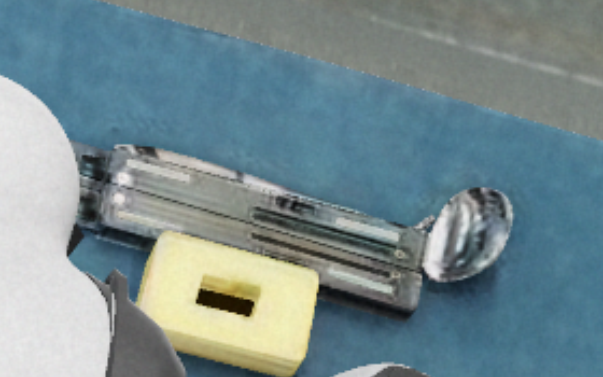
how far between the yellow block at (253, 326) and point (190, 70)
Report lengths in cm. That's roughly 21 cm.
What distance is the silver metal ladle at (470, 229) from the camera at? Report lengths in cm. I'd say 212 cm.
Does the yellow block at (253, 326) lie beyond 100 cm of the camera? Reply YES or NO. YES.
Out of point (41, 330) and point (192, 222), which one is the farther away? Point (192, 222), by depth.
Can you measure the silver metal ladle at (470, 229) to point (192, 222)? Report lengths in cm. Close to 20 cm.
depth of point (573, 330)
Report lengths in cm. Depth: 211 cm.
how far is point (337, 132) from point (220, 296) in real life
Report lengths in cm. It's about 17 cm.
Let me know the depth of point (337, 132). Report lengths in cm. The camera is 213 cm from point (337, 132).
